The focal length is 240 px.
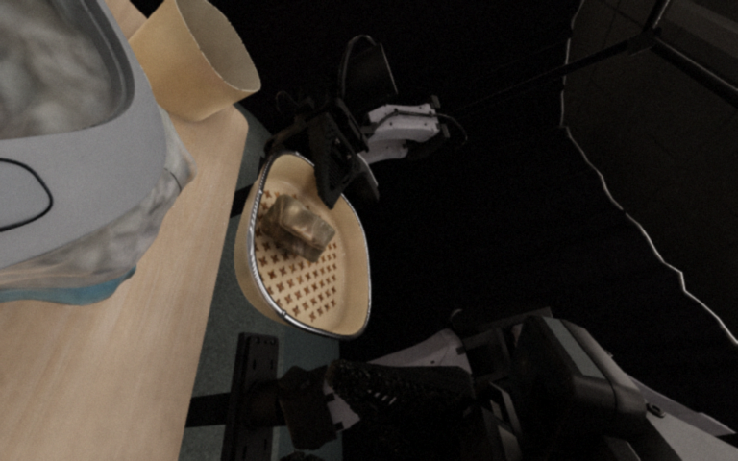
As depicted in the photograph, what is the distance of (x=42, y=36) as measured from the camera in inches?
4.87

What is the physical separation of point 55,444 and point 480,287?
6.027 feet

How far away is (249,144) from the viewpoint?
5.332 feet

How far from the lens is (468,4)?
4.421 feet

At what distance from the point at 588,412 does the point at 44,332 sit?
0.406 m

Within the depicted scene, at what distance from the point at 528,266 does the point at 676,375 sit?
2.534 ft

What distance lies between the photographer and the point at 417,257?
6.507ft

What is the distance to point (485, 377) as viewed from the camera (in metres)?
0.326

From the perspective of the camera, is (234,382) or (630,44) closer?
(234,382)

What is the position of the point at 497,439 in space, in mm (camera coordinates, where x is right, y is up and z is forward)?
(59, -96, 113)

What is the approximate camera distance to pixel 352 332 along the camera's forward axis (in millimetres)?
195

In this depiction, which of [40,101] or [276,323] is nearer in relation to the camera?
[40,101]

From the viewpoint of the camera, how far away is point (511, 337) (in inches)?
12.69

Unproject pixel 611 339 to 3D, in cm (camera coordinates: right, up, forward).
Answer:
(130.9, -58.9, 132.0)

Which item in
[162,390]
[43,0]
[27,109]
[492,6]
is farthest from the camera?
[492,6]

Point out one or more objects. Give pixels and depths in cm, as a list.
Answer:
- tea bag (297, 238): 17.2 cm

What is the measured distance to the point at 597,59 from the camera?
47.14 inches

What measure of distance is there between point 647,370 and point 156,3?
2934 mm
